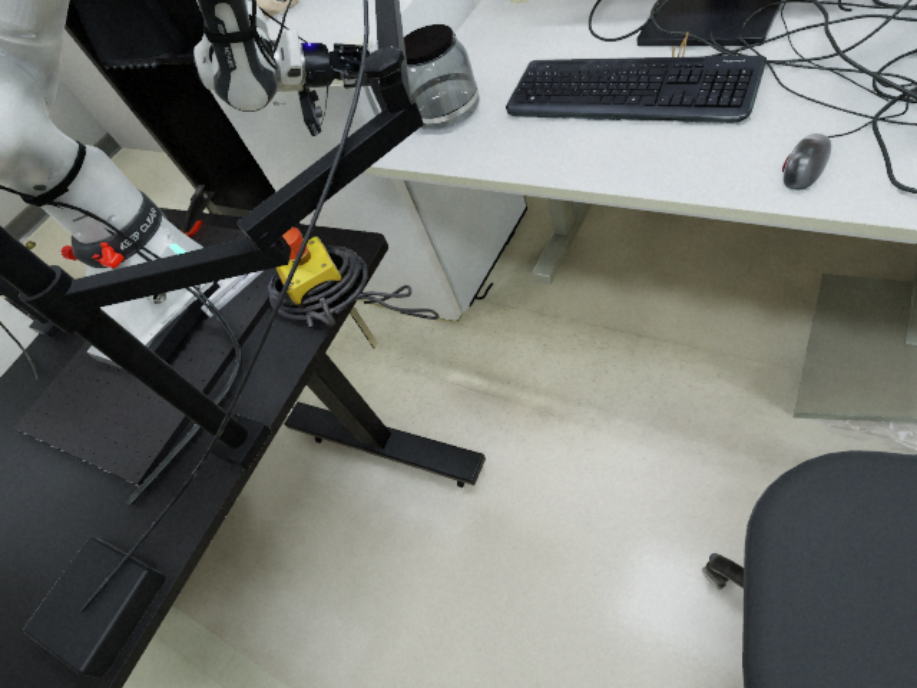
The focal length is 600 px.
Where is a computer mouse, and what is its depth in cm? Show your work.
Location: (794, 171)
Opposite edges: (787, 187), (827, 136)
Apparent span = √((827 − 787)² + (187 − 136)²) = 65 px
Actual span ≈ 9.9 cm
Depth = focal length × actual span / apparent span = 600 × 9.9 / 65 = 91.4 cm
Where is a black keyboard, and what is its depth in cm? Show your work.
Location: (737, 80)
Opposite edges: (514, 89), (757, 89)
Apparent span = 757 − 514 = 243 px
Actual span ≈ 44.4 cm
Depth = focal length × actual span / apparent span = 600 × 44.4 / 243 = 109.6 cm
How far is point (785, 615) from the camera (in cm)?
78.4
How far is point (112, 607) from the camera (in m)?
0.69
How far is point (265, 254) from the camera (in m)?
0.51
